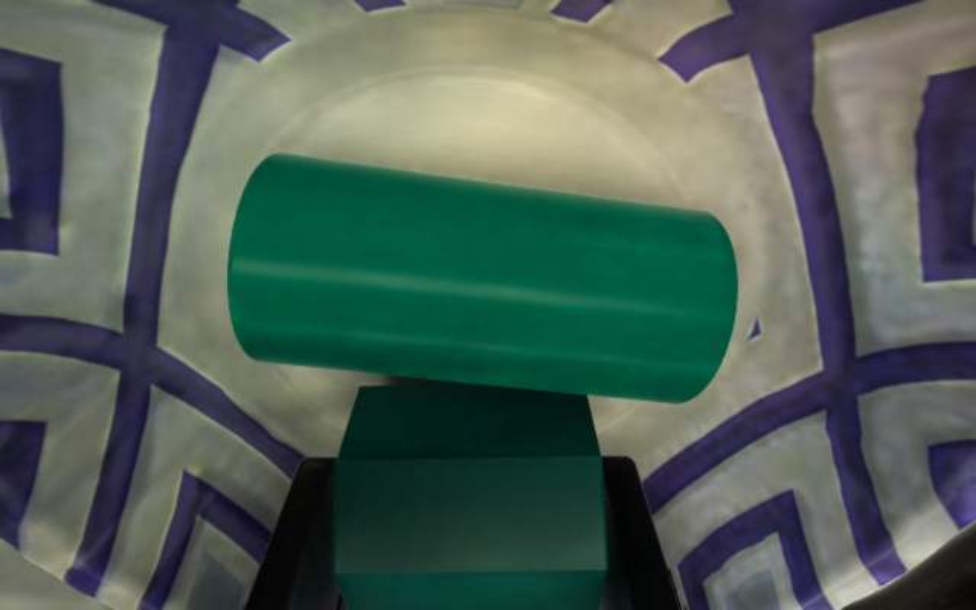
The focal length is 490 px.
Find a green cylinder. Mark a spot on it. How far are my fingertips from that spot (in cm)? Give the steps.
Where the fingertips would meet: at (470, 474), depth ~ 9.7 cm
Green cylinder: at (385, 250), depth ~ 5.5 cm
Forward = object depth - fingertip depth = 5.5 - 9.7 = -4.2 cm
Right of the fingertips ~ -0.8 cm
Down from the fingertips ~ -4.0 cm
Distance = sqrt(forward**2 + right**2 + down**2) = sqrt((-4.2)**2 + (-0.8)**2 + (-4.0)**2) = 5.9 cm
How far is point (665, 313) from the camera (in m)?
0.058
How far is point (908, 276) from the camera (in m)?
0.061
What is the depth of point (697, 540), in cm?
9.7
